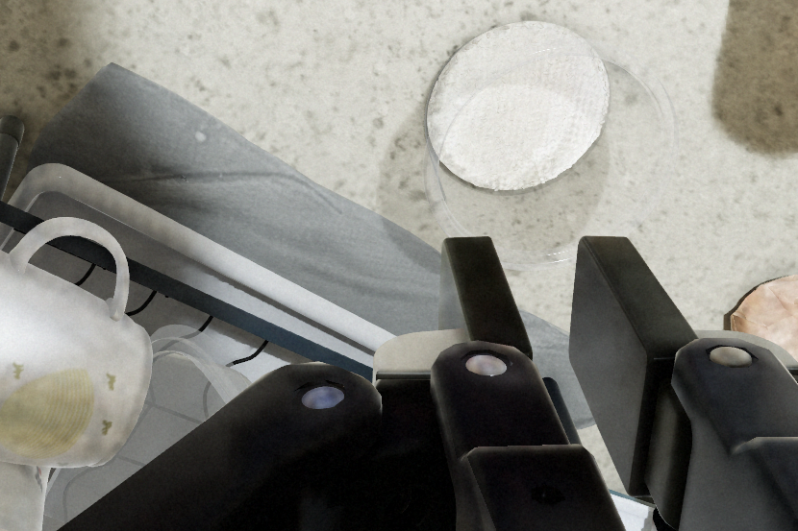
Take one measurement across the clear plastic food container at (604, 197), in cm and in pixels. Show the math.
True size ~ 13.9 cm
Edge pixels: (425, 106), (663, 195)
Size in pixels = sqrt((663 - 425)**2 + (195 - 106)**2) = 254 px
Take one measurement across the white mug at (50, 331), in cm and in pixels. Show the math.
True size ~ 12.7 cm
Edge pixels: (11, 462), (84, 220)
Size in pixels = sqrt((84 - 11)**2 + (462 - 220)**2) = 253 px
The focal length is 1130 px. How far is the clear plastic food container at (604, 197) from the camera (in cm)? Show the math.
Distance = focal length * true size / size in pixels = 1130 * 13.9 / 254 = 61.8 cm
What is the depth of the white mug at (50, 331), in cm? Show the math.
Distance = focal length * true size / size in pixels = 1130 * 12.7 / 253 = 56.7 cm
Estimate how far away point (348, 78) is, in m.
0.65
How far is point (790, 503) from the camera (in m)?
0.10
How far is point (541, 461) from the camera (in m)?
0.10
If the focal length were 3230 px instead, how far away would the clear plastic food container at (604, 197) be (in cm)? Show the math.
Distance = focal length * true size / size in pixels = 3230 * 13.9 / 254 = 176.8 cm
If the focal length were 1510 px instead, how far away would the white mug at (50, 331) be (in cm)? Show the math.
Distance = focal length * true size / size in pixels = 1510 * 12.7 / 253 = 75.8 cm
